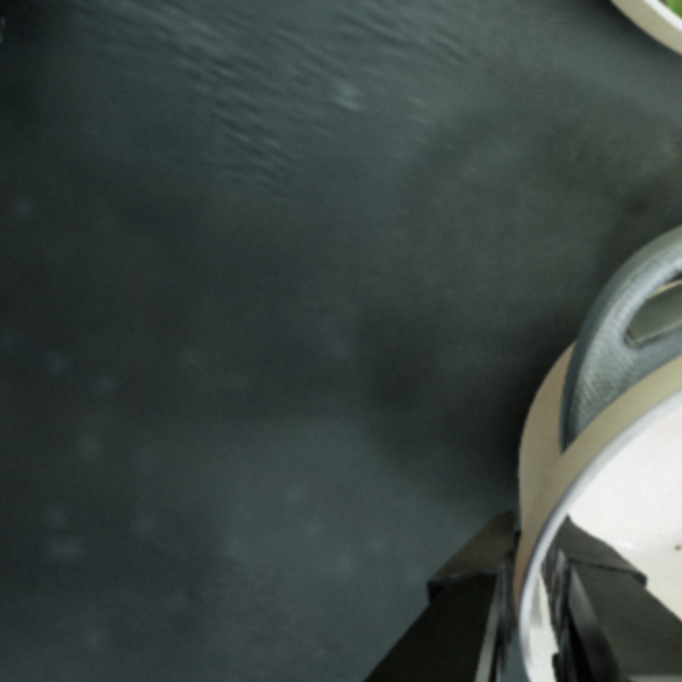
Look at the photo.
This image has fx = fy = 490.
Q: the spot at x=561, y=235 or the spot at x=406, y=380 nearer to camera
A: The spot at x=561, y=235
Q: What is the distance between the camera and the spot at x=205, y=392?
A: Approximately 16.4 cm
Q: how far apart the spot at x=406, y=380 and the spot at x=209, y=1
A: Approximately 10.2 cm
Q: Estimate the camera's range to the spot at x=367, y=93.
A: Approximately 12.0 cm
